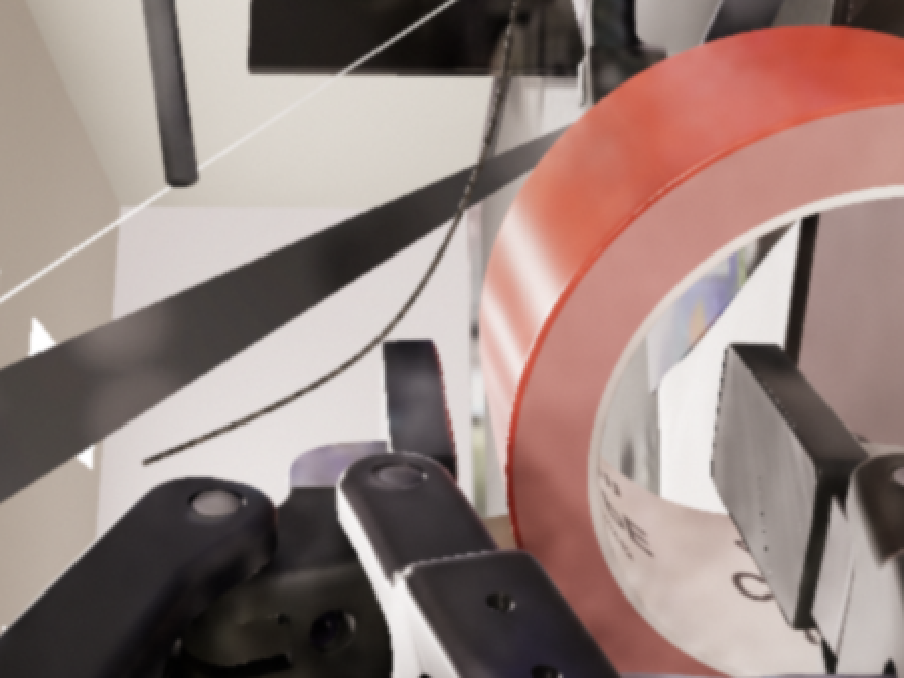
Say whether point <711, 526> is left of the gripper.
Nope.
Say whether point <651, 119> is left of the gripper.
Nope.
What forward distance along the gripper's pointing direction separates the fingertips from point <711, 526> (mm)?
Approx. 32 millimeters.
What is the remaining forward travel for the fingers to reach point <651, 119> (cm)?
Approx. 1.5 centimeters.
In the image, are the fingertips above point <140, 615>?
Yep.
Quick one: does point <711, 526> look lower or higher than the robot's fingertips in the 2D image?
Lower.
